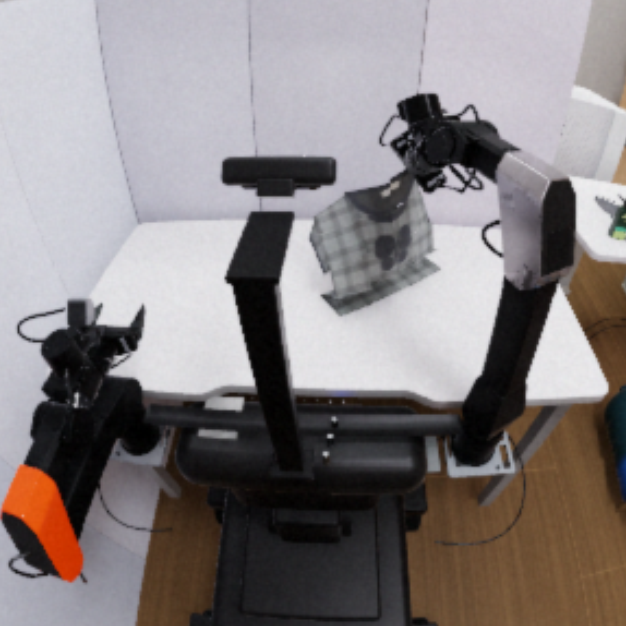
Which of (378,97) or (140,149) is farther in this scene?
(140,149)

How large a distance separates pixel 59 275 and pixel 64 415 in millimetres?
451

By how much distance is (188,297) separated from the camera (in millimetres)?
915

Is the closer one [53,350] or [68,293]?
[53,350]

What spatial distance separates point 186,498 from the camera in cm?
128.8

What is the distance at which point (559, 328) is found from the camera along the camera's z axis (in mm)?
798

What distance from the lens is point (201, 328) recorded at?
0.842 metres

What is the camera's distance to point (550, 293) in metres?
0.468

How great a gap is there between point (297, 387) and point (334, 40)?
2.507ft

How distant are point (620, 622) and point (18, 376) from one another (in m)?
1.840

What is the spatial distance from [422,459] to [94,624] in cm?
98.1

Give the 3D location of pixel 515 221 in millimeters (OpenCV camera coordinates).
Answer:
(237, -110, 430)

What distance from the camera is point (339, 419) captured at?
2.249 ft

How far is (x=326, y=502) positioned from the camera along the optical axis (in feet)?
2.503

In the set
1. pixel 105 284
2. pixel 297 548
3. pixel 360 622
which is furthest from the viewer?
pixel 105 284

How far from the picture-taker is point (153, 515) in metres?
1.231

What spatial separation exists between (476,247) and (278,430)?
2.538 feet

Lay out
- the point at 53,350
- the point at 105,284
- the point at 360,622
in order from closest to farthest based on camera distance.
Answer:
the point at 53,350 < the point at 360,622 < the point at 105,284

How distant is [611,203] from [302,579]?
65.37 inches

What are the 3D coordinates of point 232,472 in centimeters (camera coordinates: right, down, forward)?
(-14.2, 26.8, 64.9)

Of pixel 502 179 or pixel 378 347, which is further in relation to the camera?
pixel 378 347

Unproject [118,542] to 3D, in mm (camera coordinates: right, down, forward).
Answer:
(-594, 661, 980)

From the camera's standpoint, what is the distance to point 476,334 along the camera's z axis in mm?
797
